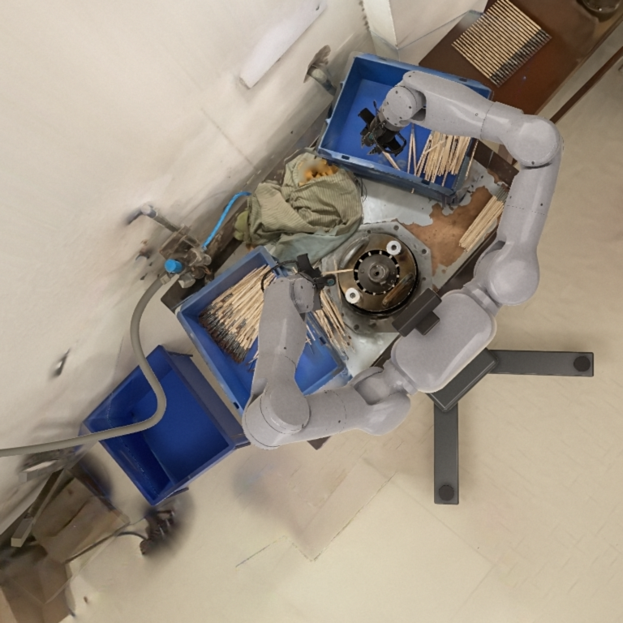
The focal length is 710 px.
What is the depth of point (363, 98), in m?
2.069
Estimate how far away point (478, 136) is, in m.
1.546
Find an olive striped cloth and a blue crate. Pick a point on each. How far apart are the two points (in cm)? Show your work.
Olive striped cloth: pixel (315, 182), depth ≈ 202.3 cm
Blue crate: pixel (218, 363), depth ≈ 199.1 cm
Offset across the image ≈ 58.6 cm
Depth offset = 202.3 − 199.1 = 3.2 cm
Straight-line distance = √(offset across the image² + depth offset²) = √(58.6² + 3.2²) = 58.7 cm
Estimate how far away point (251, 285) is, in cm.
203.7
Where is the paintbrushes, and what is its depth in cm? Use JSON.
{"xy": [252, 300], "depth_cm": 203.0}
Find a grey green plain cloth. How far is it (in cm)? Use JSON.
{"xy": [313, 247], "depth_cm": 203.5}
